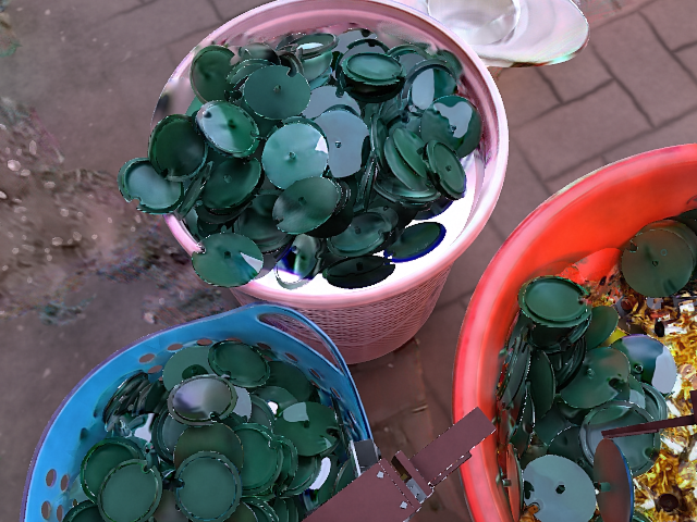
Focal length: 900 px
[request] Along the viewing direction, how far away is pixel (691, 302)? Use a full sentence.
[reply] The depth at pixel (691, 302) is 100.8 cm.
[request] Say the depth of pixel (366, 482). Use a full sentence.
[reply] The depth at pixel (366, 482) is 64.0 cm.
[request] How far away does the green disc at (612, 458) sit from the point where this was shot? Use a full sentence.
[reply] Seen from the camera, the green disc at (612, 458) lies at a depth of 72.0 cm.
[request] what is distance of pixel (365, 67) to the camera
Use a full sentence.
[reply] From the lens, pixel (365, 67) is about 106.5 cm away.
